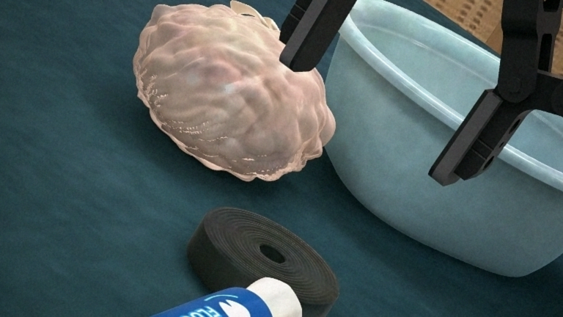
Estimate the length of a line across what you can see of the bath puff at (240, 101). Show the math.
Actual span: about 13.4 cm
Edge pixels: (155, 6), (301, 169)
Span in pixels = sqrt((301 - 155)^2 + (169 - 6)^2) = 219 px
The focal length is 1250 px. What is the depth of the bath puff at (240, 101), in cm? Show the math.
Distance from the camera = focal length * actual span / span in pixels = 1250 * 13.4 / 219 = 76.5 cm
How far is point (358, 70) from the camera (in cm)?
80.9
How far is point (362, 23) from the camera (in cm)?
91.5
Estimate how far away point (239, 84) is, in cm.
70.5
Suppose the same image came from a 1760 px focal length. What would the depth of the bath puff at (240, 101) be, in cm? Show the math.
Distance from the camera = focal length * actual span / span in pixels = 1760 * 13.4 / 219 = 107.7 cm
